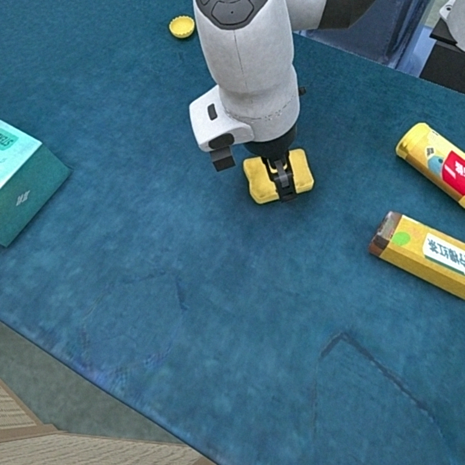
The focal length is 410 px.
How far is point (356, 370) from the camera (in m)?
0.545
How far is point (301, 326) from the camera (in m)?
0.573
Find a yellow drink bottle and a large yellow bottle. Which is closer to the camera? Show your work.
Yellow drink bottle: pixel (432, 265), depth ≈ 54.1 cm
Large yellow bottle: pixel (423, 149), depth ≈ 60.9 cm
Comparison: 54.1 < 60.9
Answer: yellow drink bottle
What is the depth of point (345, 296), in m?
0.585
